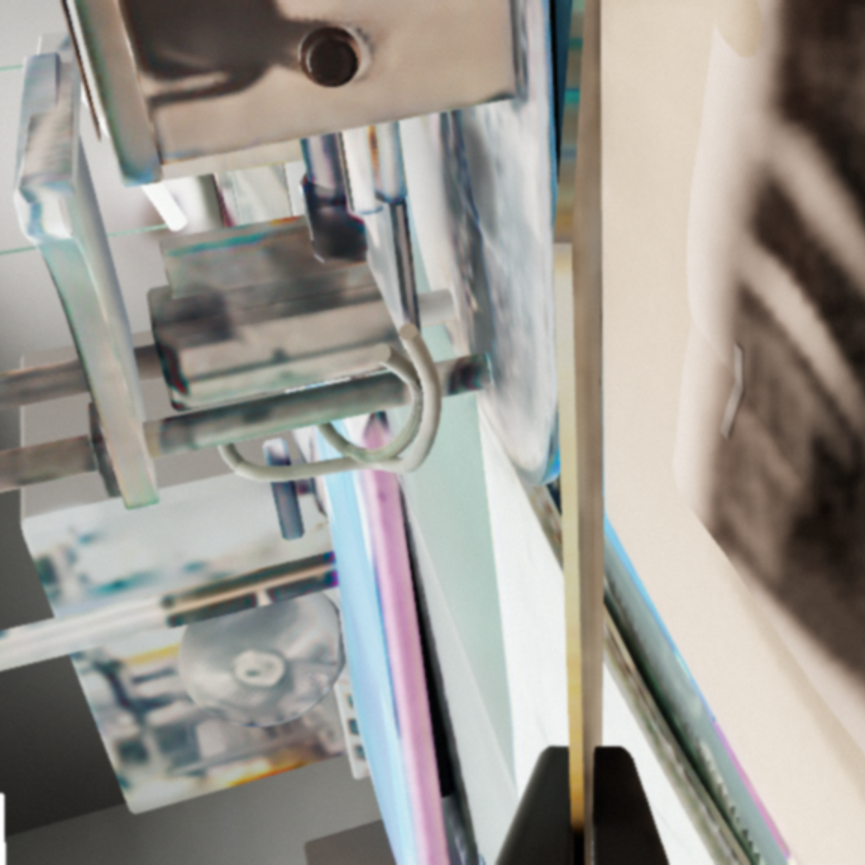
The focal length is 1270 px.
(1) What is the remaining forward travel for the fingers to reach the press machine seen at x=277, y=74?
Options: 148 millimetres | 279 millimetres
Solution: 279 millimetres
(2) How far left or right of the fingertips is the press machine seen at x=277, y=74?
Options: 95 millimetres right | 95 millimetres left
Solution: 95 millimetres left
